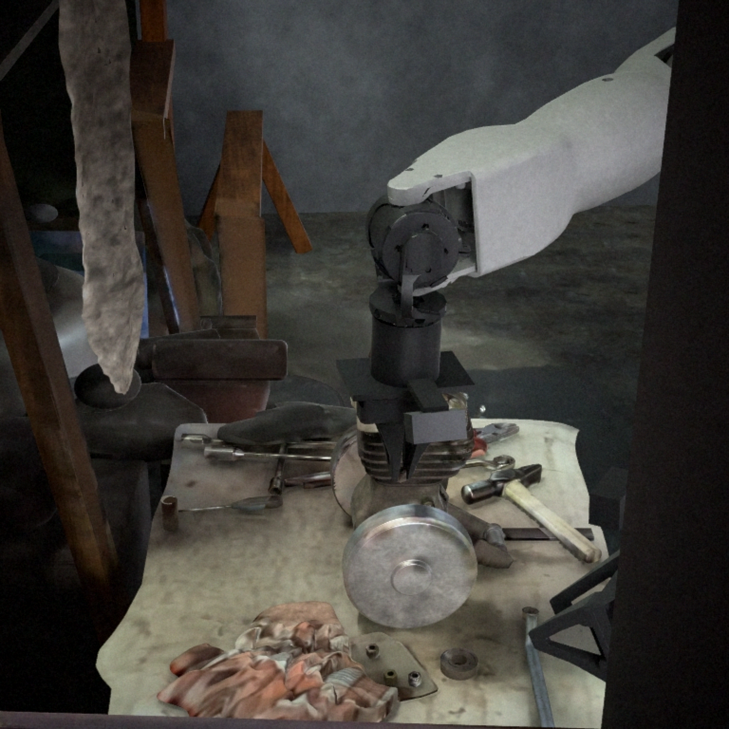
### is the spot at (205, 570) more distant from the lens than the spot at (719, 567)
Format: JSON
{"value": true}

### Quick one: depth of the wooden handled hammer @ (518, 477) in metres? No need to be exact. Format: JSON
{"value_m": 1.4}

### Guess how far the dark grey guard plate @ (333, 421) is from the lens. (Unit: metres) No need to be exact. Format: JSON
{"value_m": 1.6}

### is the spot at (286, 265) behind the spot at (508, 479) depth-wise
Format: JSON
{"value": true}

### Check: the spot at (67, 558) nearer than 2.7 metres to camera? Format: JSON
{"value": true}

### what is distance between the spot at (719, 567) and the wooden handled hammer @ (518, 477)
(Unit: metres) No need to be exact. Format: JSON
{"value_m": 1.0}

